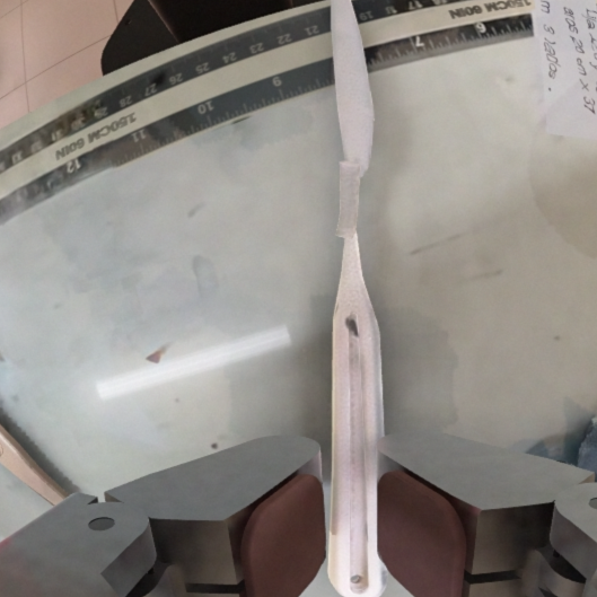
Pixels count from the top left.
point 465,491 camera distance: 0.077 m.
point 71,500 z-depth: 0.075 m.
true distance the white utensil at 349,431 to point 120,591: 0.074 m.
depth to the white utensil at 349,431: 0.117 m.
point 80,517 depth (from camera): 0.068 m.
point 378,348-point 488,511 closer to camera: Point 488,511.
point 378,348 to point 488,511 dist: 0.055 m.
